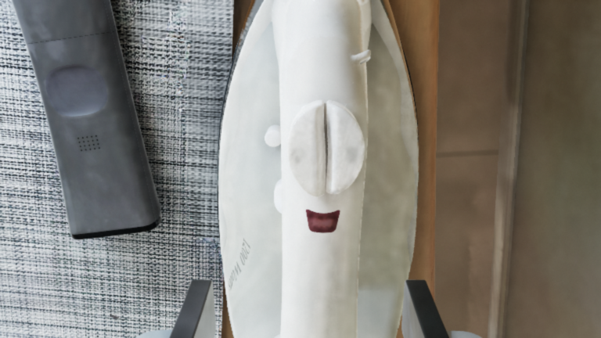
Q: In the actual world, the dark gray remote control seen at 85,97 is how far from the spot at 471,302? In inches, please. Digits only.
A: 36.8
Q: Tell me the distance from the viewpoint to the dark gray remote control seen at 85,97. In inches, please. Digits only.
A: 11.1
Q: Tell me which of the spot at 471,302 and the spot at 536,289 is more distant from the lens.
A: spot at 471,302
